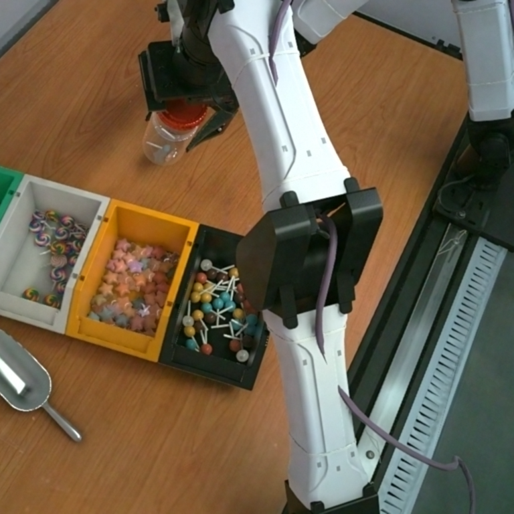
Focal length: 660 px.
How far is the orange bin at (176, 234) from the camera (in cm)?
85.3
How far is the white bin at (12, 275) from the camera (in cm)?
85.8
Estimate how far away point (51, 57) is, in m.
1.09
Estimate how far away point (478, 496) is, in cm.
79.3
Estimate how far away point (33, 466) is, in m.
0.77
